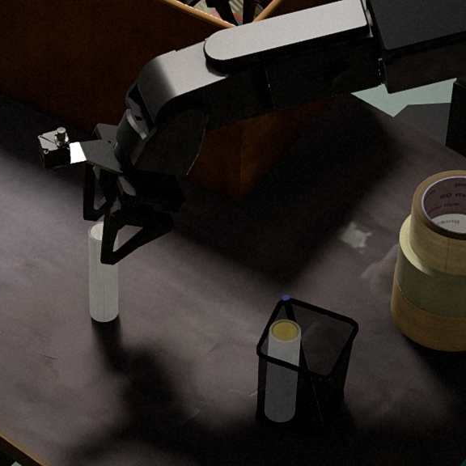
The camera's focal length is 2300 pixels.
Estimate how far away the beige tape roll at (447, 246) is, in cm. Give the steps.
True size ≈ 9.5 cm
Edge pixels: (437, 174), (437, 270)
Size in pixels = 270 - 174 = 96 px
Distance from the camera = focal length * true size / size in pixels = 2300 * 9.5 / 96 = 227.6 cm
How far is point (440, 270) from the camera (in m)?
2.181
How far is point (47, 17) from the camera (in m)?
2.386
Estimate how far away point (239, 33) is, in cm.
208.4
